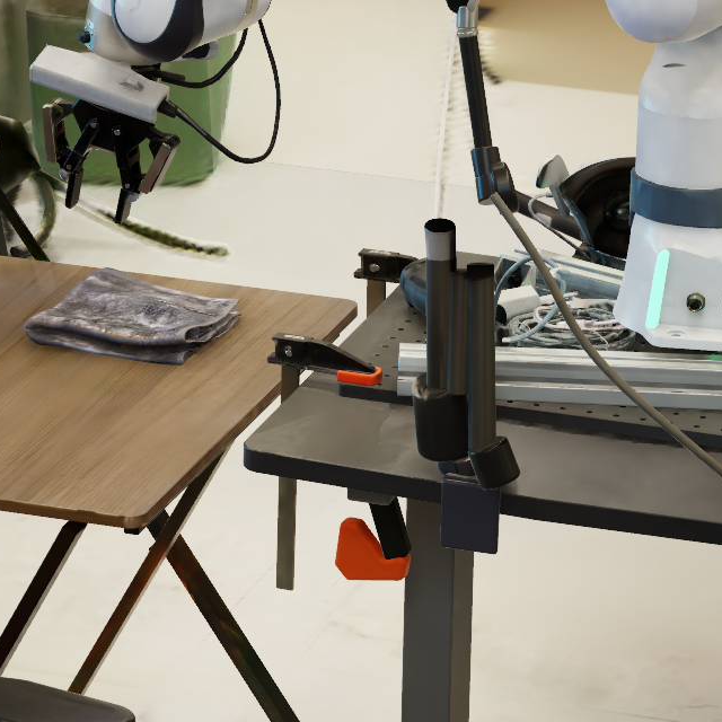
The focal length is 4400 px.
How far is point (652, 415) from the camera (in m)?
3.744
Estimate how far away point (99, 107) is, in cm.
432.4
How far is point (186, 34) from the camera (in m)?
4.148
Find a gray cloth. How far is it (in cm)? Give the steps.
Pixel: (99, 324)
Endpoints: (58, 303), (226, 332)
Size in pixels = √((226 - 58)² + (332 - 303)²) = 170 px
Real size ≈ 17.3 cm
Distance from the camera = focal length · real size / size in pixels = 4400 · 17.3 / 170 = 447.8 cm
